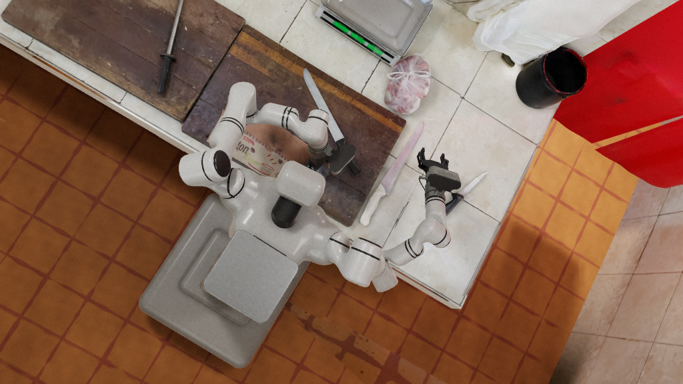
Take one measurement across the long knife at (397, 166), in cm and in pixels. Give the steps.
Actual size ≈ 37.2 cm
Edges: (360, 222), (420, 134)
Size in the image = √((420 - 360)² + (222 - 134)²) = 107 px
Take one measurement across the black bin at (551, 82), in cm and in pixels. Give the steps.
Actual size ≈ 24.6 cm
Edges: (518, 96), (584, 61)
Size in the image = √((584 - 518)² + (96 - 61)²) = 75 px
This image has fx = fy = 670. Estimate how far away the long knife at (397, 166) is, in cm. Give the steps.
Distance from the camera = focal length × actual size / size in the image = 670 × 37.2 / 107 = 232.9 cm
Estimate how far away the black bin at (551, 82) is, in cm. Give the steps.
Distance from the camera = focal length × actual size / size in the image = 670 × 24.6 / 75 = 219.8 cm
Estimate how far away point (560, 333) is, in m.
3.27
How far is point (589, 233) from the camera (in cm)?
337.7
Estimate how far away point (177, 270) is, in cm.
262.0
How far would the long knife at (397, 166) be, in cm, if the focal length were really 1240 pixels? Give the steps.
Distance from the camera = focal length × actual size / size in the image = 1240 × 37.2 / 107 = 431.1 cm
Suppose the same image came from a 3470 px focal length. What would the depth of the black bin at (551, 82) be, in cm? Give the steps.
Distance from the camera = focal length × actual size / size in the image = 3470 × 24.6 / 75 = 1138.2 cm
